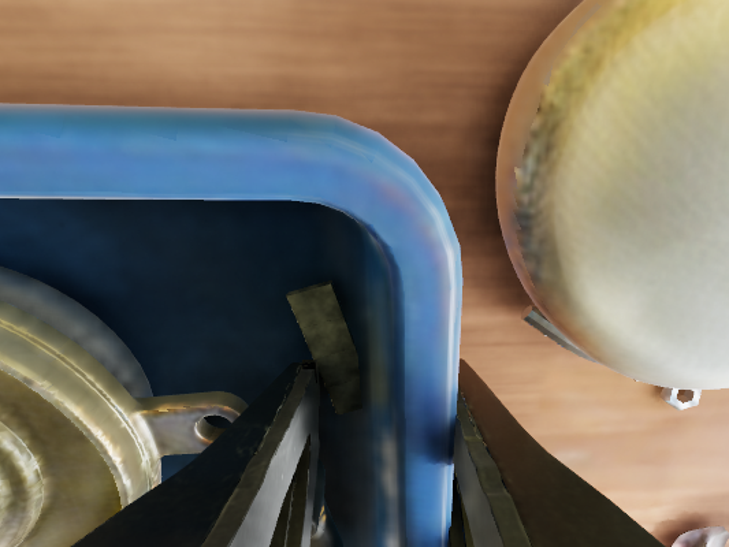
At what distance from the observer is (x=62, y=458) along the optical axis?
89mm

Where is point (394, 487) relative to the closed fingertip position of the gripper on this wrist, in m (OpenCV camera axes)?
(0.002, 0.012, -0.020)

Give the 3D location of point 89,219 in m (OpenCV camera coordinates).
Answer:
(-0.047, -0.009, 0.089)

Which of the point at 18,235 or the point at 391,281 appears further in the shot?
the point at 18,235

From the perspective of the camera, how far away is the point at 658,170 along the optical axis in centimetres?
6.3

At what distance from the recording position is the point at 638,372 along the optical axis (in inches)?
2.96

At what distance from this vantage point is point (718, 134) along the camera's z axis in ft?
0.20

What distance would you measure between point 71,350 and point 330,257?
0.04 m

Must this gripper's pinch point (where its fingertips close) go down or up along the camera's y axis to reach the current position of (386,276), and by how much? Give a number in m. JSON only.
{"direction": "up", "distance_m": 0.022}

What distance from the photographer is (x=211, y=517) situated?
53mm

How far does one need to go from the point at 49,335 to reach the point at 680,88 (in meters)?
0.09

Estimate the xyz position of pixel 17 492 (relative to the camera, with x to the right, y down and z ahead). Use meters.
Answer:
(-0.058, 0.037, 0.087)

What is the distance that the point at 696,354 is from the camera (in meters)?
0.07

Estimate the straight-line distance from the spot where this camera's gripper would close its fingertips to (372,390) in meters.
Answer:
0.005

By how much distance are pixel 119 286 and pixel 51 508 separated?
41 mm

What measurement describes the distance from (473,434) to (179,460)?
77 millimetres

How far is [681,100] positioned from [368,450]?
87 mm

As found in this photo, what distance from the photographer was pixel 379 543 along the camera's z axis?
0.12 meters

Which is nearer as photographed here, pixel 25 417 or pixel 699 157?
pixel 699 157

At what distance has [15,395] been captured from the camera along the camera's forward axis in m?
0.08

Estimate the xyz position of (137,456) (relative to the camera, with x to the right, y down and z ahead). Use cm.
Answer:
(-3.8, 3.1, 8.6)

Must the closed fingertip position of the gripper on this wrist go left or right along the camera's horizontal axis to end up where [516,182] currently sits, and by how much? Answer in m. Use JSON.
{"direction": "right", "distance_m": 0.018}

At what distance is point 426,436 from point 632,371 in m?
0.03

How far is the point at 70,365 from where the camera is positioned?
79mm
